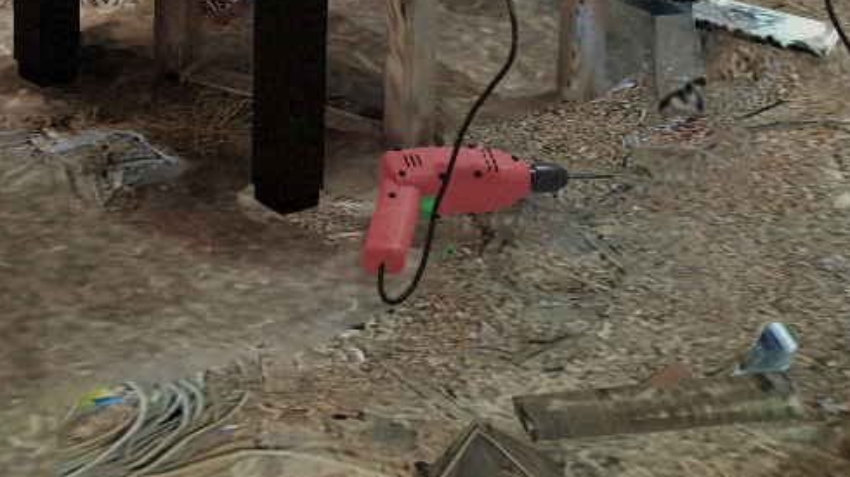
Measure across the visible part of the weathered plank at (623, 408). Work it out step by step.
Real size ≈ 27.1 cm
Endpoints: (519, 418), (799, 393)
Size in the image = √((799 - 519)² + (418 - 393)²) = 281 px
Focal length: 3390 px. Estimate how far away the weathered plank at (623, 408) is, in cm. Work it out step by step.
Distance = focal length × real size / size in the image = 3390 × 27.1 / 281 = 326.9 cm
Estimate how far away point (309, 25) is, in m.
3.617
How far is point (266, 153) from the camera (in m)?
3.671
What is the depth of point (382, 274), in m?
3.514
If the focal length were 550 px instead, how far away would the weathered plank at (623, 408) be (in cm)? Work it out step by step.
Distance = focal length × real size / size in the image = 550 × 27.1 / 281 = 53.0 cm
